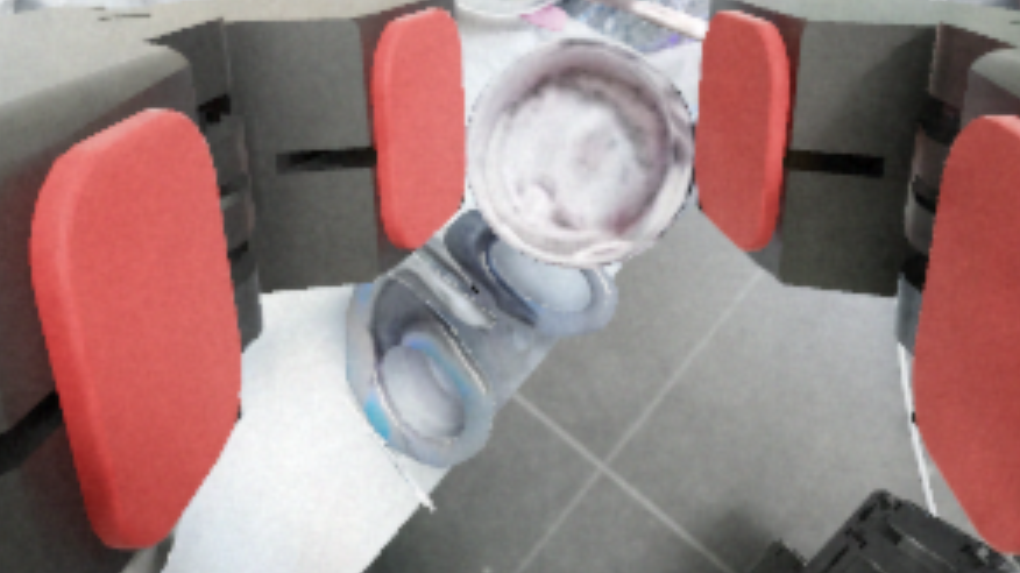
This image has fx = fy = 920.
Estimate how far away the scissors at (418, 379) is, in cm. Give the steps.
Physical size ≈ 6.1 cm
Edges: (416, 460), (422, 262)
Apparent size = √((422 - 416)² + (460 - 262)²) = 198 px
Depth = focal length × physical size / apparent size = 920 × 6.1 / 198 = 28.3 cm
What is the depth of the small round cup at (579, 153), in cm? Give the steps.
Physical size ≈ 4.5 cm
Edges: (579, 34), (579, 269)
Apparent size = 269 - 34 = 235 px
Depth = focal length × physical size / apparent size = 920 × 4.5 / 235 = 17.6 cm
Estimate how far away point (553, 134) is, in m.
0.181
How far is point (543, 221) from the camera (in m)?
0.180
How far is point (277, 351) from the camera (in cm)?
28.8
